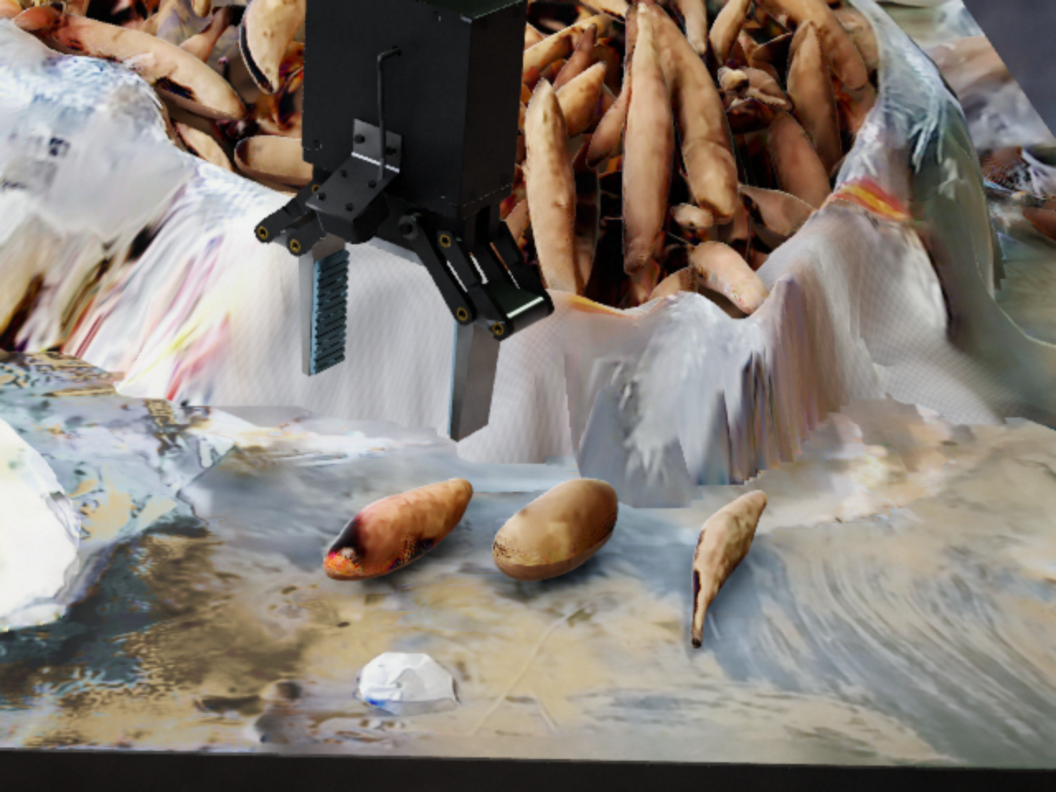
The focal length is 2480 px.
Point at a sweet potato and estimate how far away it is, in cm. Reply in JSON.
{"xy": [548, 139], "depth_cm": 137.6}
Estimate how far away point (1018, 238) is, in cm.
163.0
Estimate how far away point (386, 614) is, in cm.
118.1
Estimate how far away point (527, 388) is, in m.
1.310
